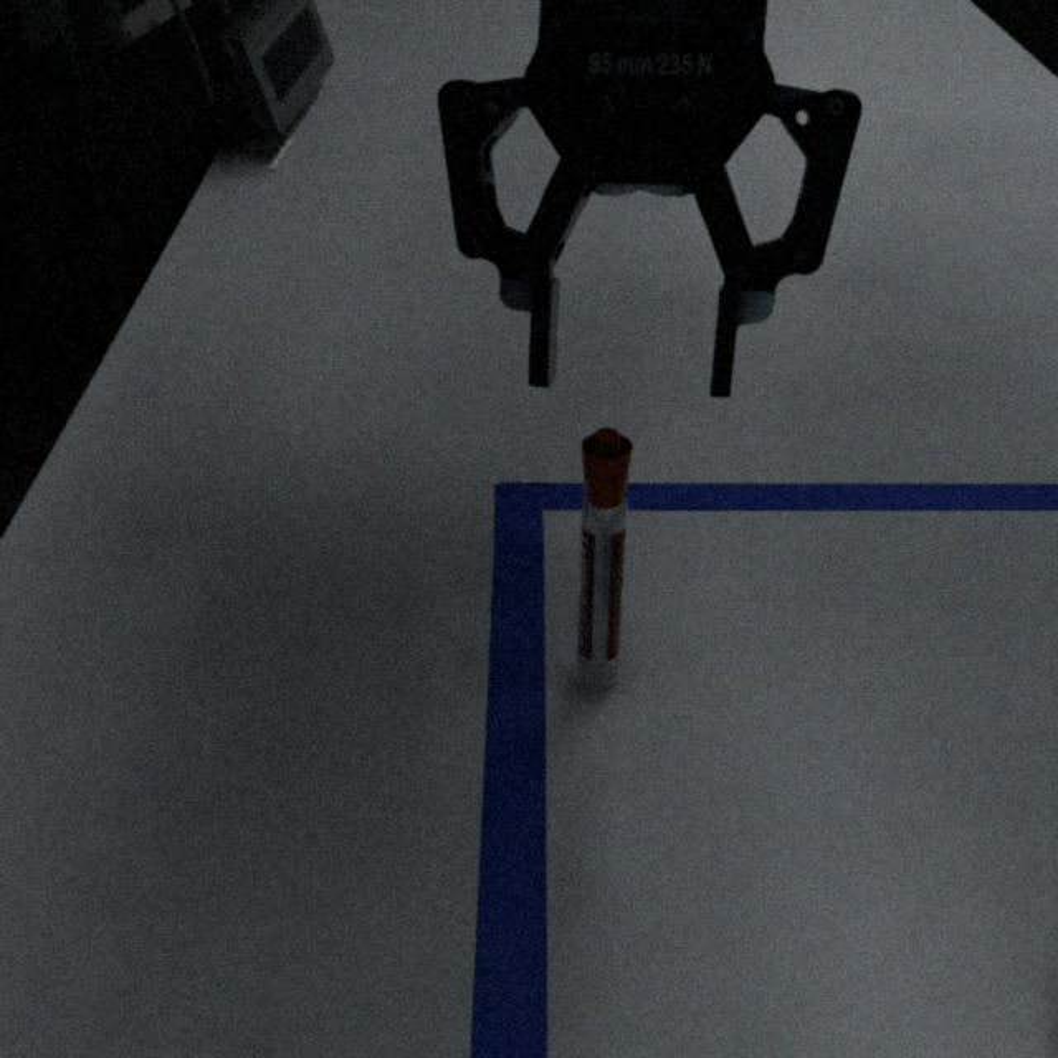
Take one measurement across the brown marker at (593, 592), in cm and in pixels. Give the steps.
True span ≈ 1.7 cm
Endpoints: (578, 592), (622, 594)
Span in the image = √((622 - 578)² + (594 - 592)²) = 44 px
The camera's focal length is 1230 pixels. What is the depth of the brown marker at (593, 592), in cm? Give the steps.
Distance from the camera = focal length · true span / span in the image = 1230 · 1.7 / 44 = 47.5 cm
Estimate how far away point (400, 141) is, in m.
1.03
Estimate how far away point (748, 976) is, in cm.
40.0
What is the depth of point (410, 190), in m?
0.95
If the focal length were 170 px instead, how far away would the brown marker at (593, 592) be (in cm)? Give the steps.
Distance from the camera = focal length · true span / span in the image = 170 · 1.7 / 44 = 6.6 cm
